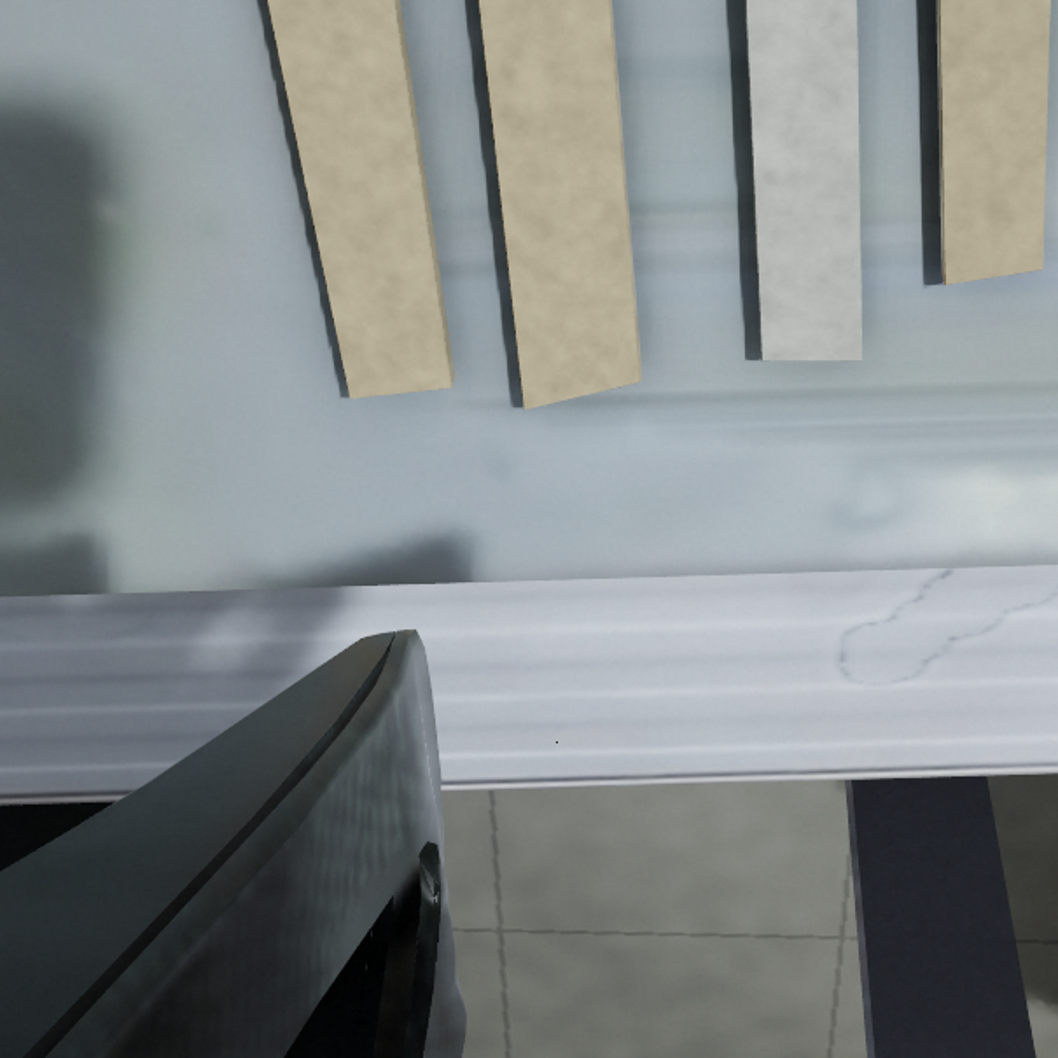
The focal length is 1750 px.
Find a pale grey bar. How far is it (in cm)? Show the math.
Pixel: (794, 91)
Endpoints: (752, 150), (858, 148)
Size in pixels = √((858 − 752)² + (150 − 148)²) = 106 px
Physical size ≈ 1.1 cm
Depth = focal length × physical size / size in pixels = 1750 × 1.1 / 106 = 18.2 cm
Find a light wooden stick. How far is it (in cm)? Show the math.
Pixel: (555, 27)
Endpoints: (496, 174), (624, 160)
Size in pixels = √((624 − 496)² + (174 − 160)²) = 129 px
Physical size ≈ 1.3 cm
Depth = focal length × physical size / size in pixels = 1750 × 1.3 / 129 = 17.6 cm
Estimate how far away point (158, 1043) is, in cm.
5.4
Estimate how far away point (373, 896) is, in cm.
7.9
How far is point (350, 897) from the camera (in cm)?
7.6
